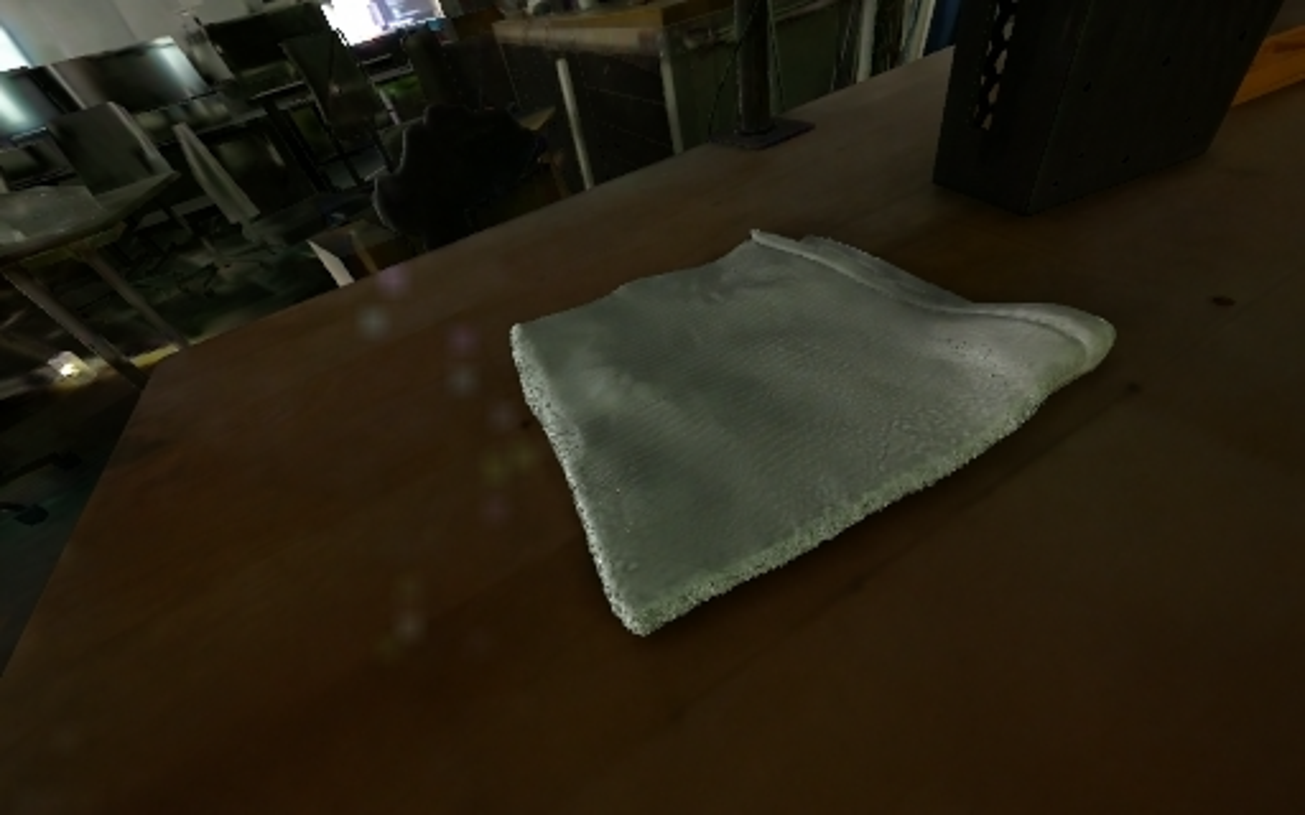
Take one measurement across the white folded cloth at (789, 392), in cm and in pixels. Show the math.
Actual size: about 20.3 cm
Edges: (568, 484), (1006, 303)
Size in pixels = sqrt((1006 - 568)^2 + (484 - 303)^2) = 474 px
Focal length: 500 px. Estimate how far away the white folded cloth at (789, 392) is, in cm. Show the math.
Depth = focal length * actual size / size in pixels = 500 * 20.3 / 474 = 21.4 cm
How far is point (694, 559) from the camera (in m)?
0.163
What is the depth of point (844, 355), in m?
0.225
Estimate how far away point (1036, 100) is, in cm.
26.8
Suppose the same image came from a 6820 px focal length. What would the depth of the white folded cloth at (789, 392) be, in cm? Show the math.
Depth = focal length * actual size / size in pixels = 6820 * 20.3 / 474 = 292.1 cm
